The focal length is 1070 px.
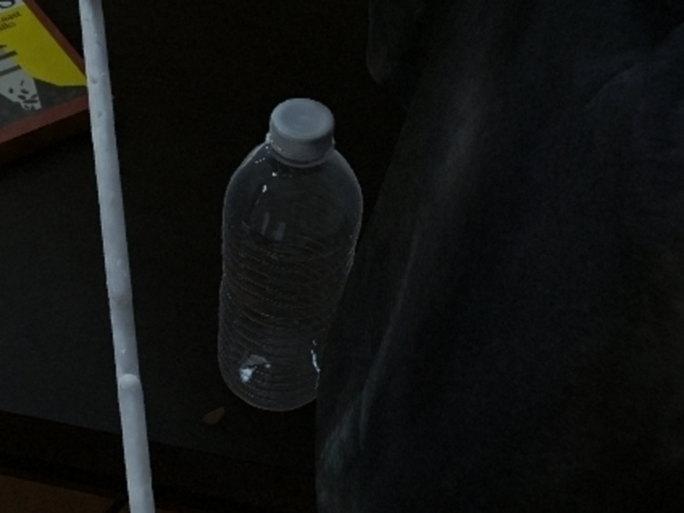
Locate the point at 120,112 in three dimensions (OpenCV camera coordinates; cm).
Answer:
(-15.8, -10.3, 74.7)

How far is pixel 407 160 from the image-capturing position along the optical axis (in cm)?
36.5

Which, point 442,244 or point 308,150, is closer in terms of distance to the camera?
point 442,244

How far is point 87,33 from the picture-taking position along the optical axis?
31.4cm

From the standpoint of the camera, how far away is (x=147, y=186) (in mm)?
706

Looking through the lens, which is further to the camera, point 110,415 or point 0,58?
point 0,58

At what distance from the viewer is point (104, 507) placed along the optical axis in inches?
40.97

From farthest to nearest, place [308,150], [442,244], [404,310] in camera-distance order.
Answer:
[308,150] > [404,310] > [442,244]

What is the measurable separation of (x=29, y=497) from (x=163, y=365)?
49.8 cm

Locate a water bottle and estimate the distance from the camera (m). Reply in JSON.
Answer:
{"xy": [279, 268], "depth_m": 0.501}

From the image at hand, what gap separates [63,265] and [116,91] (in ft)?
0.536

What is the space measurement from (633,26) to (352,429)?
8.02 inches

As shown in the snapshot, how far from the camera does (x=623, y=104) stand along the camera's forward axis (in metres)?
0.195

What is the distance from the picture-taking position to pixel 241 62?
2.603 feet

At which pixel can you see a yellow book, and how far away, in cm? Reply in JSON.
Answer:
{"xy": [20, 99], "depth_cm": 71.7}

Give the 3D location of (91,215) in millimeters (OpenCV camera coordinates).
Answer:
(-164, -27, 684)

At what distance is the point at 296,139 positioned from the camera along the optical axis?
1.516 ft

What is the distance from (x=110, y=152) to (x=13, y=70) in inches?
18.39

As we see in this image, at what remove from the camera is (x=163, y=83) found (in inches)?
30.33
